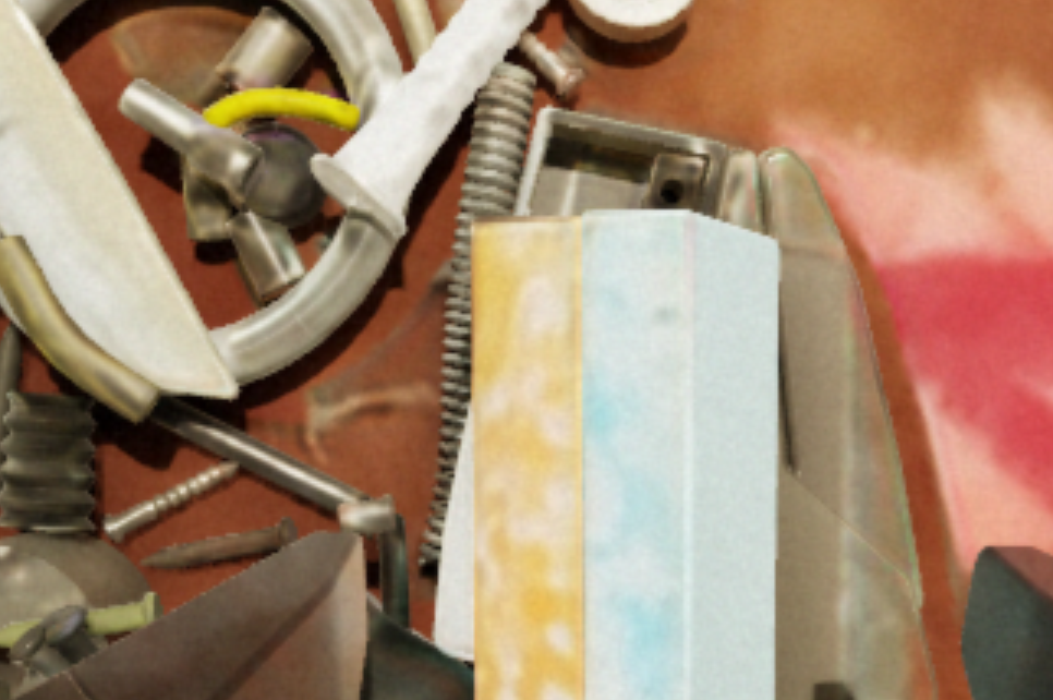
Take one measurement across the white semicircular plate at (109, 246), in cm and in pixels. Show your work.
Real span: about 1.3 cm
Edges: (19, 235), (120, 176)
Apparent span = sqrt((120 - 19)^2 + (235 - 176)^2) = 117 px
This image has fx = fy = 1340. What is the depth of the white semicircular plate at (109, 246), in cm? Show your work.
Distance = focal length * real span / apparent span = 1340 * 1.3 / 117 = 14.9 cm
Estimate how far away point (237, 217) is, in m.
0.15
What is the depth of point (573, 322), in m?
0.13
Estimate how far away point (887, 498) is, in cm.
15.3
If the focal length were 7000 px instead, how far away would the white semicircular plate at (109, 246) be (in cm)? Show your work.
Distance = focal length * real span / apparent span = 7000 * 1.3 / 117 = 77.8 cm
